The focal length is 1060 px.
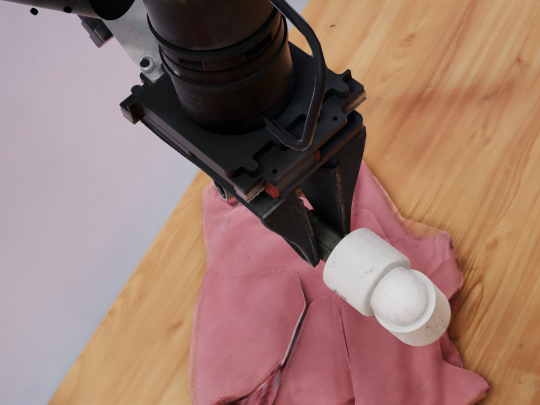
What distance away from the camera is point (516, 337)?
68.2cm

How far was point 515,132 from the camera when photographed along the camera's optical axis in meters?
0.787

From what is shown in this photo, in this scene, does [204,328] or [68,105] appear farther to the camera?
[68,105]

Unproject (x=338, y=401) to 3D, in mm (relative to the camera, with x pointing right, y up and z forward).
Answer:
(45, -130, 696)

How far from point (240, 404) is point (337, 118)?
328 mm

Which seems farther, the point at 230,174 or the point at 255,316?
the point at 255,316

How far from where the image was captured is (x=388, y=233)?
30.73 inches

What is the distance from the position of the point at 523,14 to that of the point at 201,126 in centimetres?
43.9

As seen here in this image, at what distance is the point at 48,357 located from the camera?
935 millimetres

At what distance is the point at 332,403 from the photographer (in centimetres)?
69.5

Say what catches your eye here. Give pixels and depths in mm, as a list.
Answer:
- white pipe fitting (366, 264): 538 mm

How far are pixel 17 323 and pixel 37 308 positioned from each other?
0.022 metres

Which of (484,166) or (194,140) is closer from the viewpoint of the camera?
(194,140)

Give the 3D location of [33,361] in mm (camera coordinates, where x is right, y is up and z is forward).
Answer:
(-205, -138, 925)

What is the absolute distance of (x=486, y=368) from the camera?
0.681 meters

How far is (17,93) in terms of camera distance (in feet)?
2.865

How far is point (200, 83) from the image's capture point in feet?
1.551

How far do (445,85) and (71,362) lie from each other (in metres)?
0.408
